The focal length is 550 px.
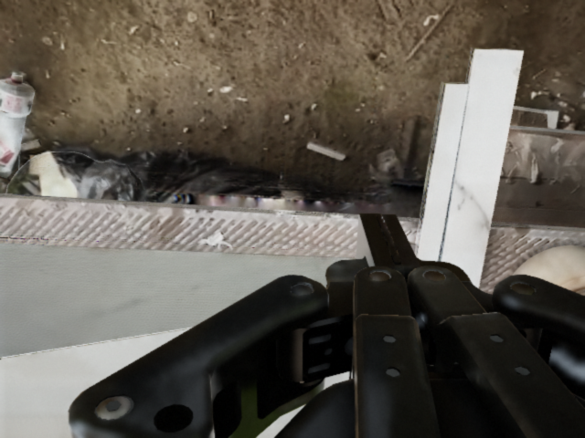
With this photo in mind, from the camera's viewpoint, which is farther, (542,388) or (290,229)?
(290,229)

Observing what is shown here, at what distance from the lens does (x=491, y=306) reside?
0.411ft

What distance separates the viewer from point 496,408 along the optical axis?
0.284 feet

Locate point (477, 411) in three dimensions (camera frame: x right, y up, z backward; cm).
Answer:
(3.1, -3.2, -9.1)

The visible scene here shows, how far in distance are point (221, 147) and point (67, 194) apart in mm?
382

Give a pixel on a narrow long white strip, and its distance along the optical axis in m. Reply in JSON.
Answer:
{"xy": [439, 168], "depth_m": 0.451}

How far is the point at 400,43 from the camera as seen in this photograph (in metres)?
1.277

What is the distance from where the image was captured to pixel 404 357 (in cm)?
9.3

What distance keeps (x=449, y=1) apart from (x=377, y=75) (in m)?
0.222

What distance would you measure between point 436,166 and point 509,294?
34.3 cm

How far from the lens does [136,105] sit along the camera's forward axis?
1.337 meters

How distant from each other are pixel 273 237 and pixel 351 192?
0.947 metres

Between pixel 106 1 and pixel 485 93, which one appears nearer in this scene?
pixel 485 93

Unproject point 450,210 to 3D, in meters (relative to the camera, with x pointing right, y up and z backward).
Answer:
(0.134, 0.007, -0.469)

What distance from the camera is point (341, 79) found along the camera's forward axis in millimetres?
1306

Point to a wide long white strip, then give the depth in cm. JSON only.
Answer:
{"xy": [503, 67], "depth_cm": 42.4}

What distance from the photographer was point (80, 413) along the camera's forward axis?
86 mm

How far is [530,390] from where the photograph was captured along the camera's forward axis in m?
0.086

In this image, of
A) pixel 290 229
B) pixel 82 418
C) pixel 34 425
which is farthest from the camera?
pixel 290 229
